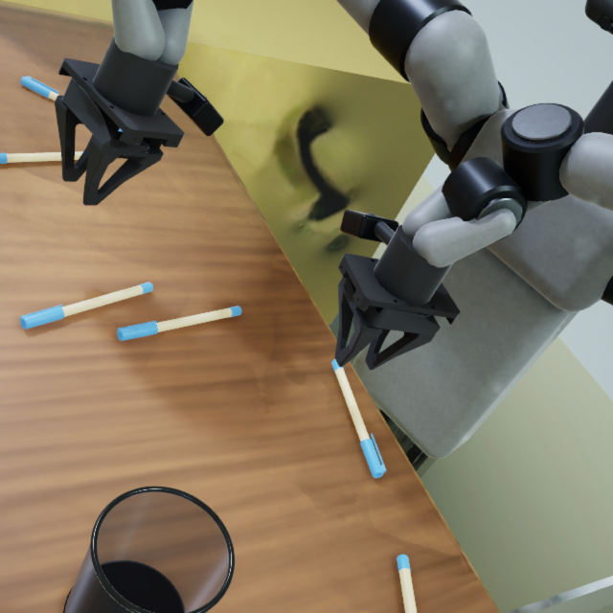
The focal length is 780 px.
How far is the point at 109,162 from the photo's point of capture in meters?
0.650

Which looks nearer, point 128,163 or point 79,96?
point 79,96

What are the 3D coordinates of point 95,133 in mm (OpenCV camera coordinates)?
(-172, -141, 636)

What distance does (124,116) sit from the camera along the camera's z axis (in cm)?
62.9

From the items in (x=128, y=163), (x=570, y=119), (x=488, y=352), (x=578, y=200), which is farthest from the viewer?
(x=488, y=352)

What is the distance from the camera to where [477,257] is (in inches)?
33.52

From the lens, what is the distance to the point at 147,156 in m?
0.670

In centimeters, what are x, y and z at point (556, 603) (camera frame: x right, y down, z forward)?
(23.7, 28.1, 73.9)

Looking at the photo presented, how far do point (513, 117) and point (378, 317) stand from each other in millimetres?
198

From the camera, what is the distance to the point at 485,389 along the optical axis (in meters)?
0.890

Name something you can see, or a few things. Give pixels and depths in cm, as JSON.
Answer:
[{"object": "blue capped beige pen", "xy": [337, 370], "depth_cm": 79.4}]

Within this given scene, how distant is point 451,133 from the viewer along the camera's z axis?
83.8 centimetres

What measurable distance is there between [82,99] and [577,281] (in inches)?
19.02

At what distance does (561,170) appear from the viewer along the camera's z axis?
2.011 feet

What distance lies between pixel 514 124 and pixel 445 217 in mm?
93

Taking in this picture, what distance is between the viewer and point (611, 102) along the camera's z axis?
2.428ft

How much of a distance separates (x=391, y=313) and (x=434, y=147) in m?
0.303

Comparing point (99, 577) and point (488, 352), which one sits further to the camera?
point (488, 352)
